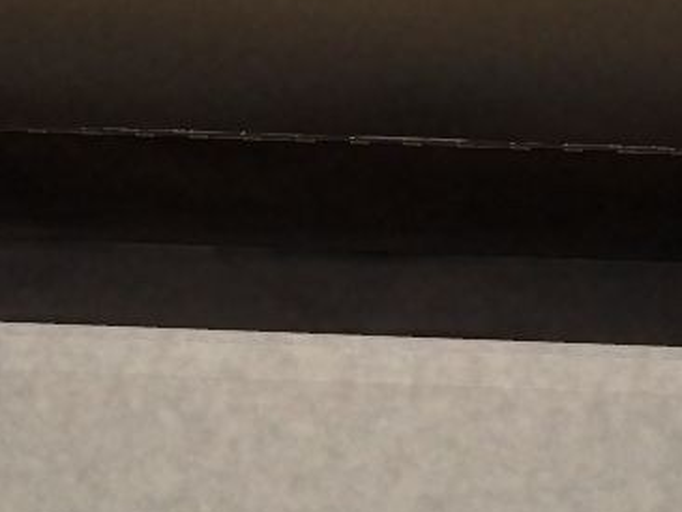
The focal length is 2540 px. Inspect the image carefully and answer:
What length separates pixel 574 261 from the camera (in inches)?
56.92

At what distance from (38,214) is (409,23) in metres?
0.636

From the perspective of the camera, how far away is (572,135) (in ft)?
2.695

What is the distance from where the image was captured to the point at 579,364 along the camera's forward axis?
0.422 metres

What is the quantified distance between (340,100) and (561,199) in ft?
0.967

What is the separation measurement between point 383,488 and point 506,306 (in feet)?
3.377

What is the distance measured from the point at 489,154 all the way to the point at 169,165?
0.143 metres

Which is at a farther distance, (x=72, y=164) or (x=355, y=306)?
(x=355, y=306)

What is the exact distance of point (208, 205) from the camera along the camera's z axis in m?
1.127

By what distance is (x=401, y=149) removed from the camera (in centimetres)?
87.0

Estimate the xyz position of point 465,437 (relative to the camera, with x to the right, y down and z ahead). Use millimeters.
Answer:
(21, 30, 420)

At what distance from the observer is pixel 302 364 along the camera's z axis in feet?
1.387

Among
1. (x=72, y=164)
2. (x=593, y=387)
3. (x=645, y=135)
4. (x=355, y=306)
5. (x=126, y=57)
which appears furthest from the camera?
(x=355, y=306)

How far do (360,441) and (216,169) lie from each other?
21.73 inches

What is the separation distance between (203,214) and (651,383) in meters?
0.769

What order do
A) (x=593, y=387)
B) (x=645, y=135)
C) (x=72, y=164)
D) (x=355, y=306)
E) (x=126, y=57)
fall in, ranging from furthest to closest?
(x=355, y=306) → (x=72, y=164) → (x=645, y=135) → (x=126, y=57) → (x=593, y=387)

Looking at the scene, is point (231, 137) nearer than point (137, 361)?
No

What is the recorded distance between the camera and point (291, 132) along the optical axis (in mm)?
843

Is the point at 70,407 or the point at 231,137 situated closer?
the point at 70,407

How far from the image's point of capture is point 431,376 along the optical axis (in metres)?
0.421

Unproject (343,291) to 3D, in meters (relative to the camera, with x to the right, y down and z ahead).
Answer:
(0.002, 0.020, 1.450)

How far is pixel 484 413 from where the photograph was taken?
0.420 metres

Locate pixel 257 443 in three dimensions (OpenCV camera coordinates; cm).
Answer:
(-1.4, 3.1, 42.2)
